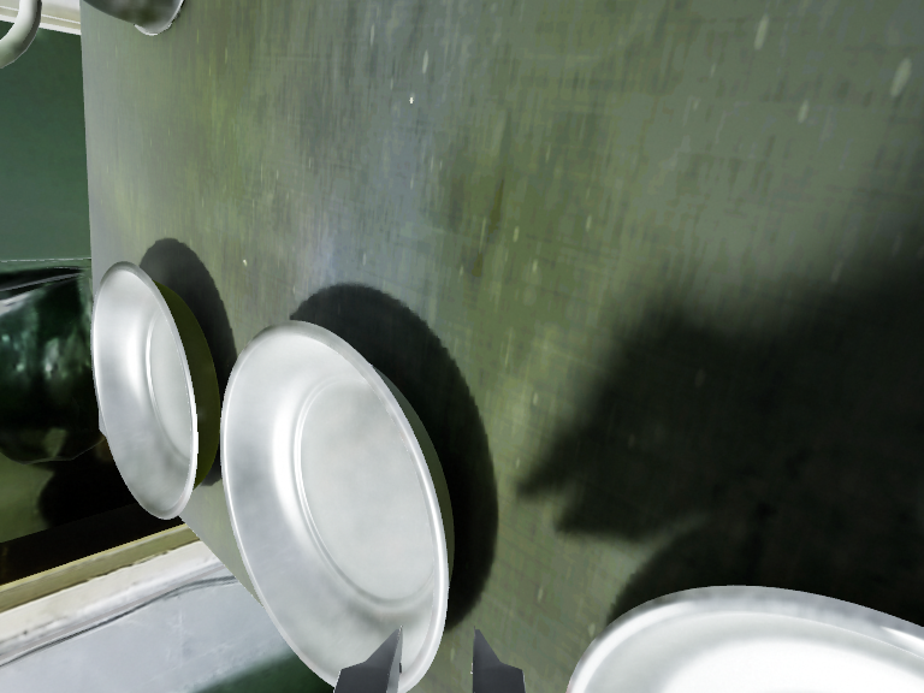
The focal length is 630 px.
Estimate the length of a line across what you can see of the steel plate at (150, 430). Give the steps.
Real size ≈ 15.3 cm
Opposite edges: (131, 262), (181, 512)
Size in pixels = √((181 − 131)² + (512 − 262)²) = 255 px
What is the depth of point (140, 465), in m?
0.445
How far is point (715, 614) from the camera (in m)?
0.160
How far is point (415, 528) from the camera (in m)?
0.272
